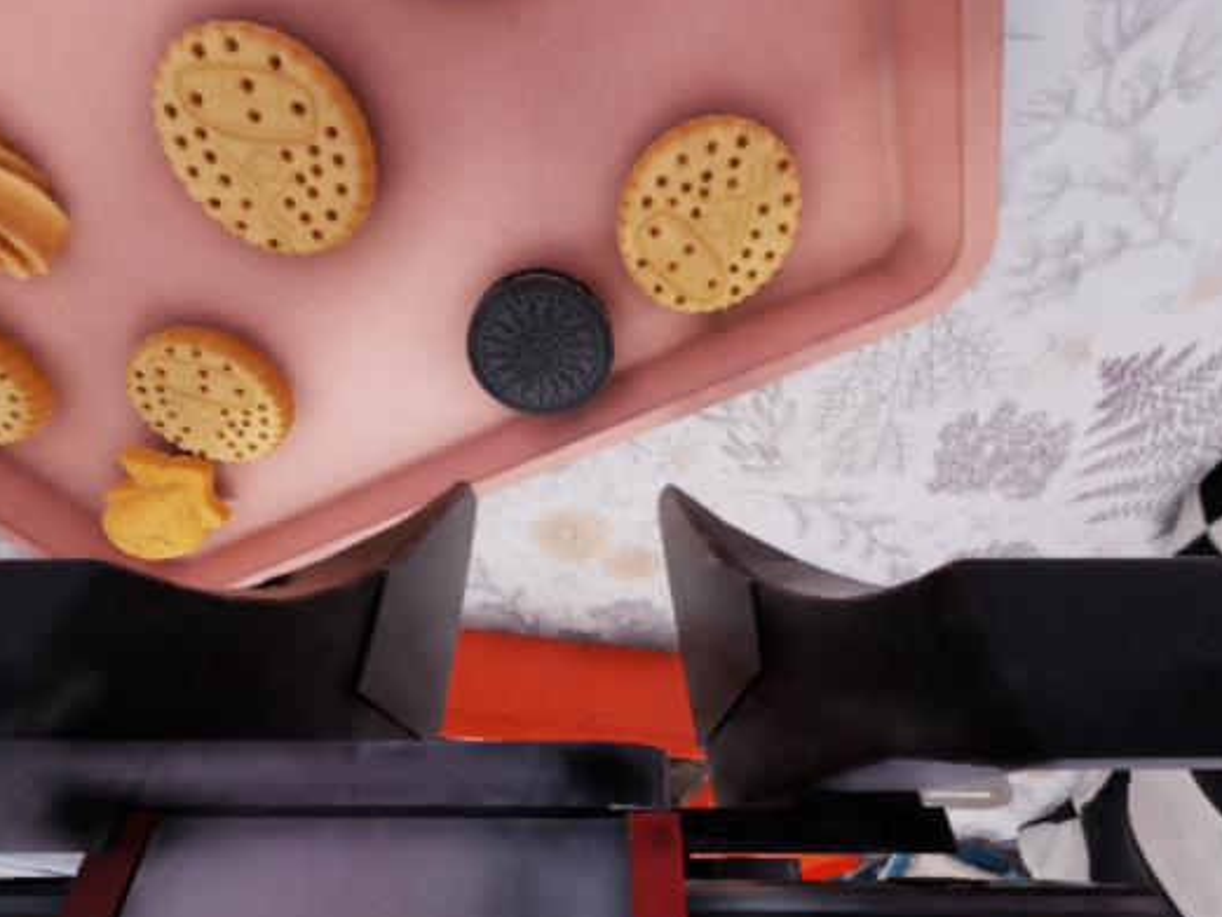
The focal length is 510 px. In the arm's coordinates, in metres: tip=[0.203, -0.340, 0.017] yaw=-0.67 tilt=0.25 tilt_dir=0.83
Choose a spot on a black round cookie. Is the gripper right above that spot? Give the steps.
Black round cookie: at (547, 357)
Spot straight below the gripper: (567, 407)
Offset right in the picture: about -0.006 m
Offset up in the picture: about 0.018 m
Picture right, in the arm's axes = (cos(yaw), sin(yaw)) = (cos(-0.67), sin(-0.67)) = (0.784, -0.621)
Picture up, in the arm's axes = (-sin(yaw), cos(yaw)) = (0.621, 0.784)
Move = offset right * picture right + offset up * picture up = -0.006 * (0.784, -0.621) + 0.018 * (0.621, 0.784) = (0.006, 0.018) m
Target = tip + move = (0.203, -0.340) + (0.006, 0.018) = (0.209, -0.322) m
Distance to move = sqrt(0.006^2 + 0.018^2) = 0.019 m
Lined up (within 0.02 m)? 0.019 < 0.02, so yes
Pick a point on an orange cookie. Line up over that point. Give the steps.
Orange cookie: at (170, 491)
Spot straight below the gripper: (567, 407)
Offset right in the picture: about -0.147 m
Offset up in the picture: about -0.032 m
Picture right, in the arm's axes = (cos(yaw), sin(yaw)) = (cos(-0.67), sin(-0.67)) = (0.784, -0.621)
Picture up, in the arm's axes = (-sin(yaw), cos(yaw)) = (0.621, 0.784)
Move = offset right * picture right + offset up * picture up = -0.147 * (0.784, -0.621) + (-0.032) * (0.621, 0.784) = (-0.135, 0.066) m
Target = tip + move = (0.203, -0.340) + (-0.135, 0.066) = (0.068, -0.274) m
Distance to move = sqrt((-0.135)^2 + 0.066^2) = 0.150 m
Lined up before the move (within 0.02 m)? 0.150 >= 0.02, so no
